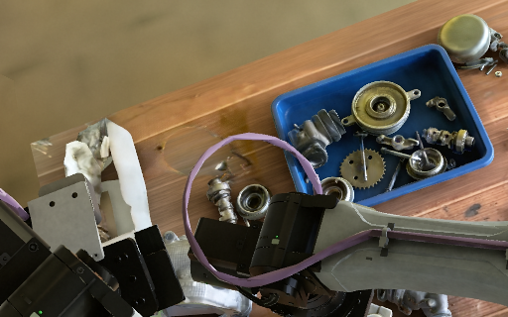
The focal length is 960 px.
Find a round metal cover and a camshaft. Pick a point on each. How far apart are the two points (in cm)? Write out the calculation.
Round metal cover: pixel (465, 41), depth ≈ 123.2 cm
Camshaft: pixel (453, 141), depth ≈ 117.9 cm
Gap across the image ≈ 13.3 cm
Depth gap = 123.2 - 117.9 = 5.3 cm
Straight-line distance = √(gap across the image² + depth gap²) = √(13.3² + 5.3²) = 14.3 cm
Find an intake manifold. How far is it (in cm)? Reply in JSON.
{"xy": [331, 127], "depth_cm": 120.0}
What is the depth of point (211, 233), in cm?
84.4
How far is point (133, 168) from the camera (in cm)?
122.7
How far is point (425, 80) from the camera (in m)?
1.250
